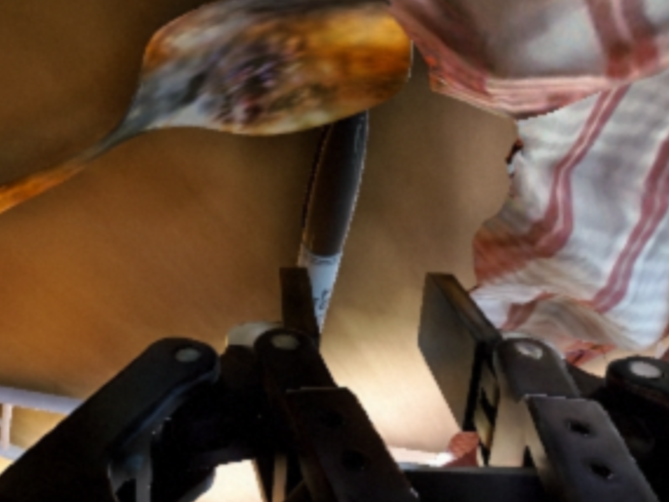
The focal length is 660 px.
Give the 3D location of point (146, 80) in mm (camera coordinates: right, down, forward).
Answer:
(-45, -40, 147)

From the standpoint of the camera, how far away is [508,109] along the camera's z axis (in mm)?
137

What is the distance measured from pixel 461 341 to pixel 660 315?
0.087 meters

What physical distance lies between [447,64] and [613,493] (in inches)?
3.10

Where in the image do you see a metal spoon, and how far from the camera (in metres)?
[285, 38], 0.144 metres

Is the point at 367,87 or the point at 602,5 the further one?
the point at 367,87

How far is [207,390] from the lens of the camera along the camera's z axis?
118 mm

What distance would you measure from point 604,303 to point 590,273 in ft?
0.049

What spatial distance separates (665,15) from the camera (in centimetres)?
12.6

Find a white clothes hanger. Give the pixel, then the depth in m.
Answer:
(24, 397), 0.254 m

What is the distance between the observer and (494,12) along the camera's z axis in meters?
0.122

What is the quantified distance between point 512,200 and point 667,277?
2.45 inches

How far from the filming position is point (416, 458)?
1.054 ft

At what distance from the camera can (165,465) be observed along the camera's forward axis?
4.84 inches

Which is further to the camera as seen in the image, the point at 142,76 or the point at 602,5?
the point at 142,76

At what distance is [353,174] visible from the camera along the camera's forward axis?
16.8 centimetres

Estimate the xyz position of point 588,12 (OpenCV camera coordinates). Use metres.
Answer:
(0.043, -0.043, 0.122)

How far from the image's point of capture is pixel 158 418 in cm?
10.4
